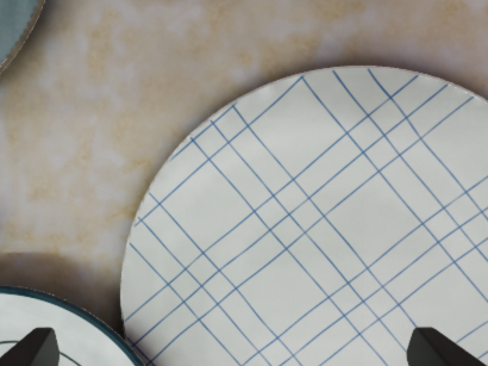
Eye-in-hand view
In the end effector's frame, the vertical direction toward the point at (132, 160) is down.
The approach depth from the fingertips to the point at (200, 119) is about 16.8cm.
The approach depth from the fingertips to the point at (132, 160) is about 16.2cm.
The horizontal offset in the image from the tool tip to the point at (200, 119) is 1.0cm left.
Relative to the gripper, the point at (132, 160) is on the left.
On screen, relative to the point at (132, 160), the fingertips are lower.
